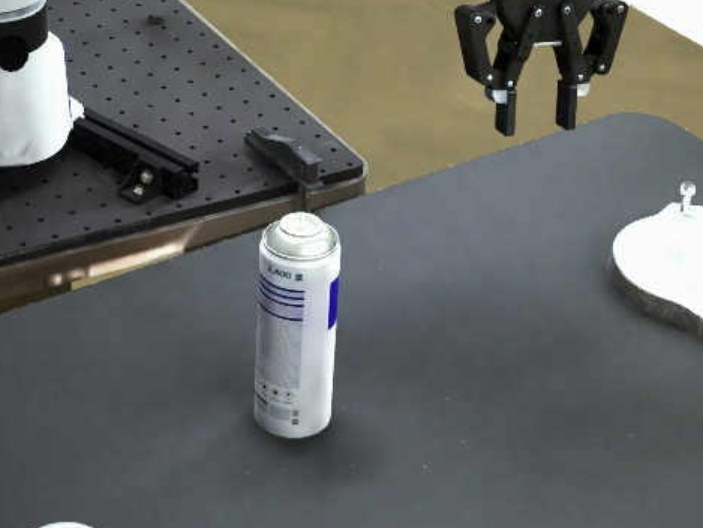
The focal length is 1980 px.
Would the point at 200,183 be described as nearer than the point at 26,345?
No

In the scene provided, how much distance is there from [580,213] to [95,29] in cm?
56.9

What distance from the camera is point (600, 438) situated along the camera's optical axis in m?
1.566

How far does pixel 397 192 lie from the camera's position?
1.866m

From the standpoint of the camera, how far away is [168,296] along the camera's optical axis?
1.701m

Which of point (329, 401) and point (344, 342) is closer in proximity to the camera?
point (329, 401)

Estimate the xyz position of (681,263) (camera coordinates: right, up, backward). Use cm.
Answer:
(29.1, 0.1, -174.7)

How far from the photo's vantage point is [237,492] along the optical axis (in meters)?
1.488

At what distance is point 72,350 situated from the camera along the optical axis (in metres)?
1.628

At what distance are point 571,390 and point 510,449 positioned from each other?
98 mm

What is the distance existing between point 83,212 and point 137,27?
37.6 cm

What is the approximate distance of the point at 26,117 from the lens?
1.767m

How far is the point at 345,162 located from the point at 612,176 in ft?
0.857

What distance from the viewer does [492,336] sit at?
1676 millimetres

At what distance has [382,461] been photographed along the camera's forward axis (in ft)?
5.014

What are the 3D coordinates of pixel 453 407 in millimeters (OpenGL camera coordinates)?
(82, -115, -1591)
